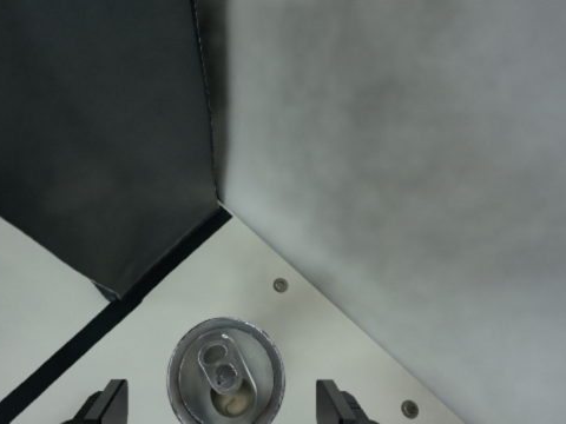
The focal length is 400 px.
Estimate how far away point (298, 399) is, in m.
0.32
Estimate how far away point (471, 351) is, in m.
0.23
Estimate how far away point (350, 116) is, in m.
0.17
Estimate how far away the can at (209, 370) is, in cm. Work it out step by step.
Actual size ≈ 5.4 cm
Edge pixels: (167, 370), (285, 370)
Apparent size = 285 - 167 = 118 px
Distance from the camera = focal length * actual size / apparent size = 400 * 5.4 / 118 = 18.3 cm
